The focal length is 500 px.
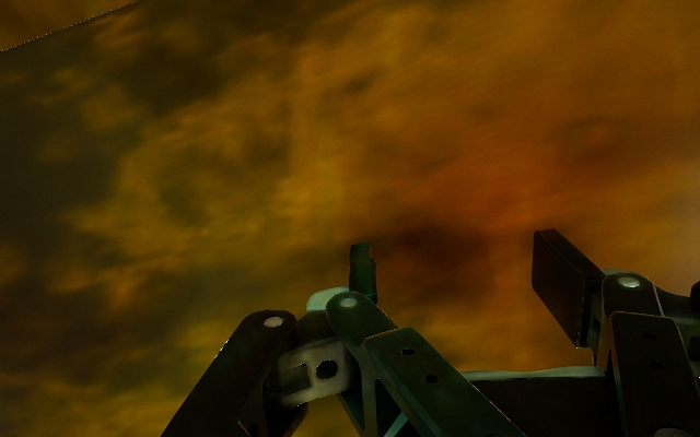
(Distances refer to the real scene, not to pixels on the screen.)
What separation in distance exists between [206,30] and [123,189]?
8.8cm

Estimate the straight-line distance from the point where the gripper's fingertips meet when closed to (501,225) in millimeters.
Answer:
51

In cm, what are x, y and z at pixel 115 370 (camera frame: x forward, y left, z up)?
(24.4, 11.4, -7.4)

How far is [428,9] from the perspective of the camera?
0.731 feet

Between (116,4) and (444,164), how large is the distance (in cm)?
29.0

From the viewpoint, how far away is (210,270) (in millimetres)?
237

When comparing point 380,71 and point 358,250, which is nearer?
point 358,250

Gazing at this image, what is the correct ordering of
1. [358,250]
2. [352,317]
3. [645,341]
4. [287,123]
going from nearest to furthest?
[645,341]
[352,317]
[358,250]
[287,123]

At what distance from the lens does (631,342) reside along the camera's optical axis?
9.5 centimetres

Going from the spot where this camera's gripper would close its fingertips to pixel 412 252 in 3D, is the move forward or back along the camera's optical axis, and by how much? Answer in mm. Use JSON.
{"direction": "forward", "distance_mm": 46}

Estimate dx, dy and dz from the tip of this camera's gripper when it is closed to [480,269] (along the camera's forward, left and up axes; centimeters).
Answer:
(4.0, -2.1, -0.8)

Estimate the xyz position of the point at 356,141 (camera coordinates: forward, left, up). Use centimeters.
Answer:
(22.6, -0.3, 3.5)

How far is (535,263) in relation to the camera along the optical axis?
0.547 ft

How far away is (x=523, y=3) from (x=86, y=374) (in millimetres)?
265

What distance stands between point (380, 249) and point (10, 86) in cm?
21.1

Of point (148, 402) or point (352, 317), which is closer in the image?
point (352, 317)

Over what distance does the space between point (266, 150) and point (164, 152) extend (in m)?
0.05

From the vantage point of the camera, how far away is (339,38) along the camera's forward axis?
0.754 ft

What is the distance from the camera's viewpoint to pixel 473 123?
0.712 feet

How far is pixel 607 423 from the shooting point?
0.09m

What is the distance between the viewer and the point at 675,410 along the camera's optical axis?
78mm

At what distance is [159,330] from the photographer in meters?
0.24

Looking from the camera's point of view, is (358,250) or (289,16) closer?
(358,250)

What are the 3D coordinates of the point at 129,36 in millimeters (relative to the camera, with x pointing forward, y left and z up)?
(250, 109, 90)

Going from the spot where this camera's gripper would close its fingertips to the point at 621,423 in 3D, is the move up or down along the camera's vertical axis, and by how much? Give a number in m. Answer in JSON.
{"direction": "down", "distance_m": 0.020}

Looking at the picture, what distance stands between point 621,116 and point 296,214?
0.470 feet

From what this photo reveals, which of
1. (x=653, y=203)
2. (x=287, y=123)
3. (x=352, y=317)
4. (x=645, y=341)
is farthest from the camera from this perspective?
(x=287, y=123)
